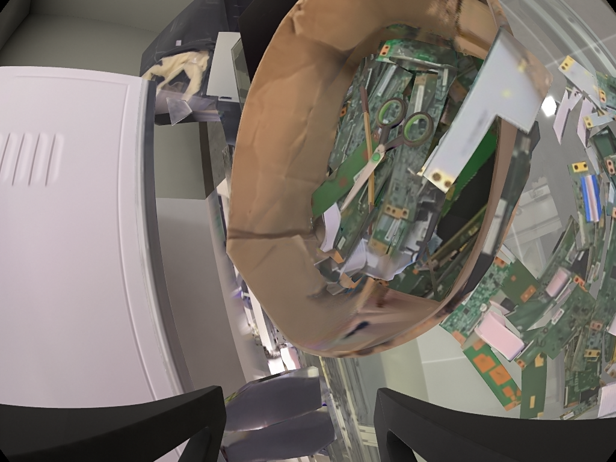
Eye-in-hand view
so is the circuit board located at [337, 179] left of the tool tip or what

No.

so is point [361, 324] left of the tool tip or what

No.

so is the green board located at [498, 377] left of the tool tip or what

No.

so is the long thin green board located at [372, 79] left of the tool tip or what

No.

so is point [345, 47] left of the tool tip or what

No.

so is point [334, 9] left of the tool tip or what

No.

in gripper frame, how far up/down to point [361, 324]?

27 mm down.

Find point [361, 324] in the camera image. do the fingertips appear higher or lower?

Lower.

